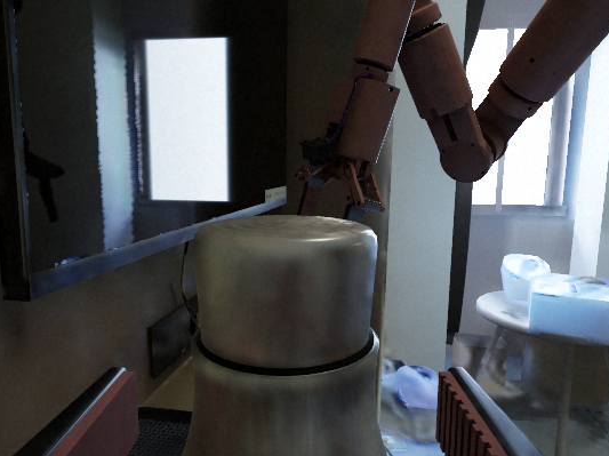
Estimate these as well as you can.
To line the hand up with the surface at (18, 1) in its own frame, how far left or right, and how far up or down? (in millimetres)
left: 209, then up: 183

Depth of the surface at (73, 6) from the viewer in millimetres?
393

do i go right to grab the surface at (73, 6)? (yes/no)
No

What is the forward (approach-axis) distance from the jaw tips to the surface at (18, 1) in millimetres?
228

